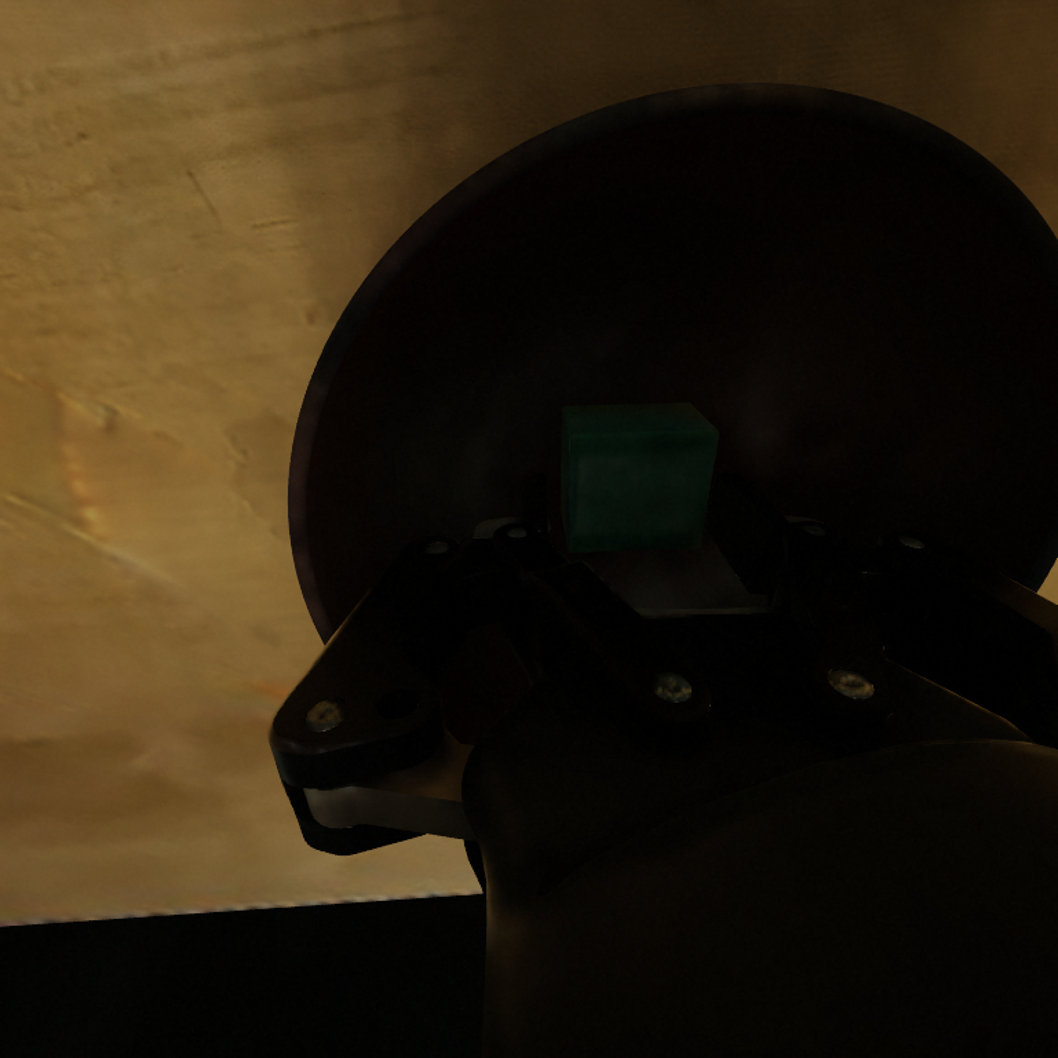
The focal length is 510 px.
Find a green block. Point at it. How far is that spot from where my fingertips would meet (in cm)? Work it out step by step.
Where the fingertips would meet: pixel (625, 494), depth ≈ 16.9 cm
Green block: pixel (655, 504), depth ≈ 14.3 cm
Ahead = object depth - fingertip depth = 14.3 - 16.9 = -2.6 cm
Right of the fingertips ≈ 0.4 cm
Down from the fingertips ≈ 0.5 cm
Distance = √(ahead² + right² + down²) = √((-2.6)² + 0.4² + 0.5²) = 2.7 cm
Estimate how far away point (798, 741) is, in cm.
6.9
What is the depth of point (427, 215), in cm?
8.1
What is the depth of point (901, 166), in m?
0.08
